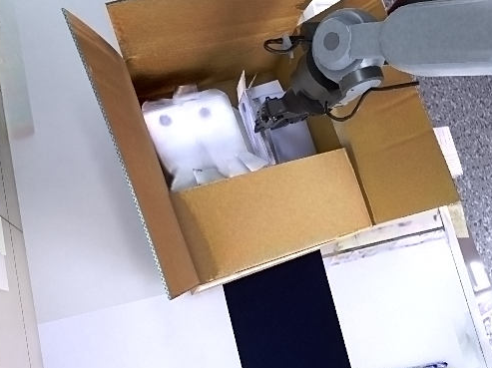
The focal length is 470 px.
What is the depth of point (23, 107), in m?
0.82
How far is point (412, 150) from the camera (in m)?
0.76
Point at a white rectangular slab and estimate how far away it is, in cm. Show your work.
Position in the image: (220, 126)
Endpoints: (197, 144), (239, 129)
Span in the image = √((239 − 197)² + (144 − 129)²) = 45 px
Actual span ≈ 7.7 cm
Depth = focal length × actual span / span in the image = 470 × 7.7 / 45 = 80.4 cm
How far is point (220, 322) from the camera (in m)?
0.83
